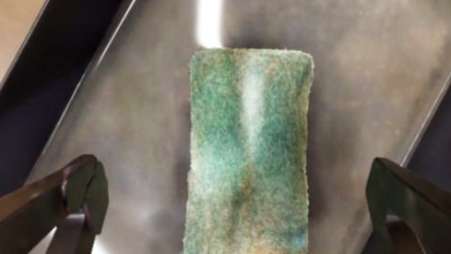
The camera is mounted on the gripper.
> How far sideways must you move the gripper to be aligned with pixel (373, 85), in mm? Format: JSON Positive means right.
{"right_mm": 70}
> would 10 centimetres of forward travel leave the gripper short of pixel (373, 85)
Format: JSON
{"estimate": false}
